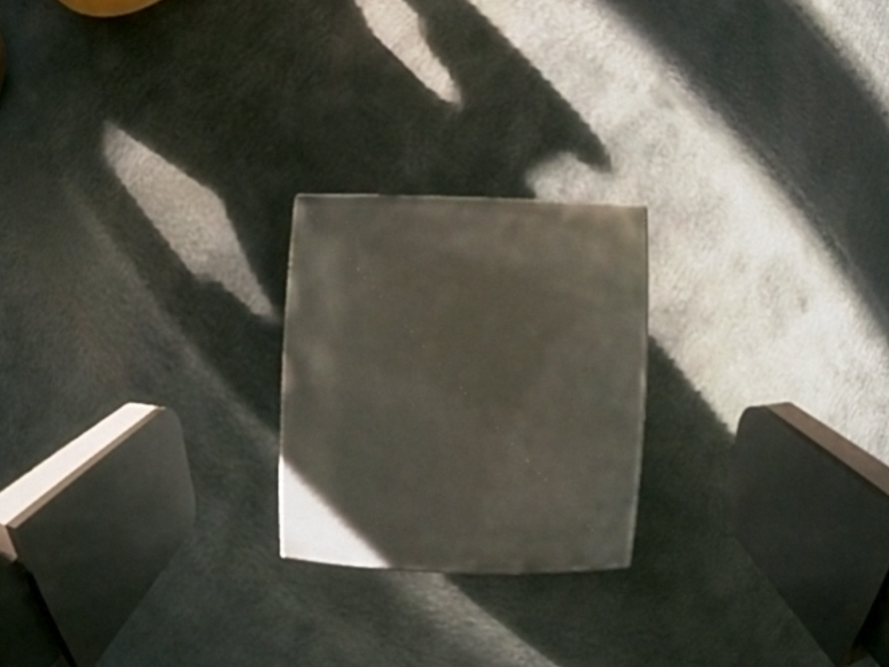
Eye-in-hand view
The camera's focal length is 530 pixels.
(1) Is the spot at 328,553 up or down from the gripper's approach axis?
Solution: Go down.
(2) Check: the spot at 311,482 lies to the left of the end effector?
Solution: yes
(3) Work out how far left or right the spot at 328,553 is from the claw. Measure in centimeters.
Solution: 2.4 centimeters left, roughly.
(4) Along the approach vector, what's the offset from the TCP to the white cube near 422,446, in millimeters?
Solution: About 11 millimeters, forward only.
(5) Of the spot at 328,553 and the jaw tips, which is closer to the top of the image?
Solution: The jaw tips are nearer the top of the image than the spot at 328,553.
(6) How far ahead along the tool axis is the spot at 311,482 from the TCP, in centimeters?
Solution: 0.9 centimeters from the fingertips.
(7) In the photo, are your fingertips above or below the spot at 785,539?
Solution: The fingertips appear above the spot at 785,539 in the photo.
